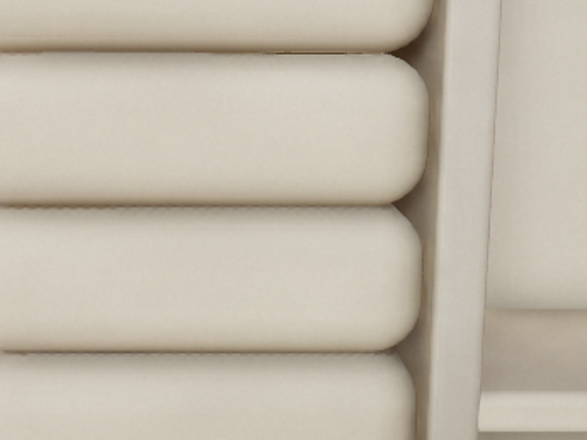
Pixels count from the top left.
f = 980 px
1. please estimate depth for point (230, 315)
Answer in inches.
2.9 in.
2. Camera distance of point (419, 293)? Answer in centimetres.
7.6 cm.
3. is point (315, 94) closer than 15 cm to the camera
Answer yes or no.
Yes.
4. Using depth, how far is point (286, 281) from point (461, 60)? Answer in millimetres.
20 mm.
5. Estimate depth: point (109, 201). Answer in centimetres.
7.2 cm.
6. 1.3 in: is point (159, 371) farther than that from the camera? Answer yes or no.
Yes.
